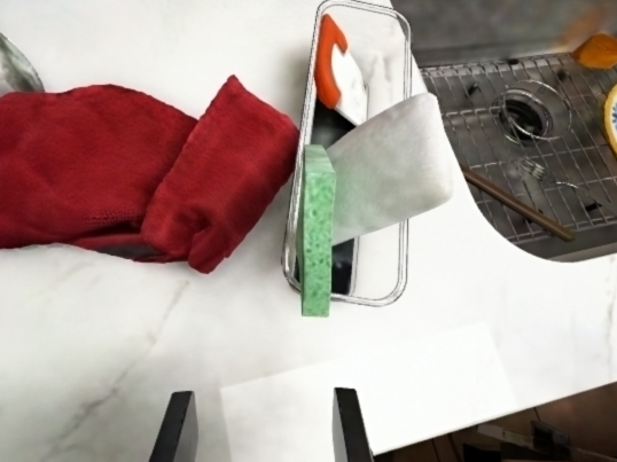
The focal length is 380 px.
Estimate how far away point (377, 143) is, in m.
0.225
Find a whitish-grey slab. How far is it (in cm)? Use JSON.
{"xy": [388, 150], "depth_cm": 21.8}
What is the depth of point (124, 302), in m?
0.255
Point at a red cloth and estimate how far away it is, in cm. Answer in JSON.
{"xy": [163, 197], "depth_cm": 22.9}
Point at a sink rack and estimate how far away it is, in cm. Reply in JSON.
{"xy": [516, 61], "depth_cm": 67.6}
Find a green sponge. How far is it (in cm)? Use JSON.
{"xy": [321, 232], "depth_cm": 16.7}
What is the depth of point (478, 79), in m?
0.692
